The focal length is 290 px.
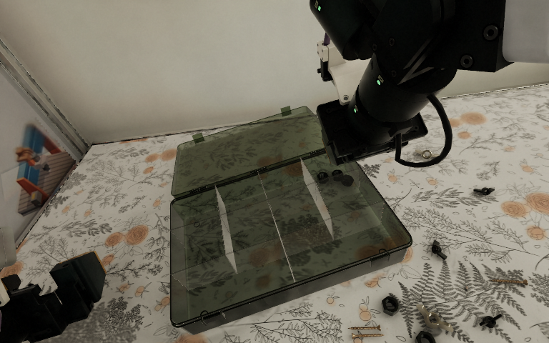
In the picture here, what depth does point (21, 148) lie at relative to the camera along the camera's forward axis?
2.010 ft

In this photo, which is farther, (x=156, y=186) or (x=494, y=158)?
(x=156, y=186)

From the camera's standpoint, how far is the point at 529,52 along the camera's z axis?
117mm

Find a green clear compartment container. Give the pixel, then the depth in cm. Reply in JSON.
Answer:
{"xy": [251, 220], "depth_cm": 43.4}

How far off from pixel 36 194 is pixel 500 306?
0.849 m

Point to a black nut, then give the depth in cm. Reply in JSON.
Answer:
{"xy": [396, 304], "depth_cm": 32.8}

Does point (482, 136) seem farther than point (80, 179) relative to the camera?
No

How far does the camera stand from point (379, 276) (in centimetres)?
36.4

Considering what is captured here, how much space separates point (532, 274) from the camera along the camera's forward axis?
1.098ft

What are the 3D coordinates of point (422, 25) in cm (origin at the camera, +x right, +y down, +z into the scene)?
(7.1, -7.0, 13.7)

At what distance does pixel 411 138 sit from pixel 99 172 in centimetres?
61.7

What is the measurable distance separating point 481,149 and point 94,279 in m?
0.601

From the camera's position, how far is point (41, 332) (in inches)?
11.76

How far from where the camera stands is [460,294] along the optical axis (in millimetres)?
333

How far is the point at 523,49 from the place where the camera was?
0.118 metres

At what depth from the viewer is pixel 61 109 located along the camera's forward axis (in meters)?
0.682

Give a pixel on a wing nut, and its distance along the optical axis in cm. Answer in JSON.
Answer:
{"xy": [427, 321], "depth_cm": 31.5}

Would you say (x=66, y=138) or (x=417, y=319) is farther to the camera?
(x=66, y=138)

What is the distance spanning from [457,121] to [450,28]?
476 millimetres

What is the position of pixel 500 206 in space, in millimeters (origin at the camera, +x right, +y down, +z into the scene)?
(317, 50, 402)
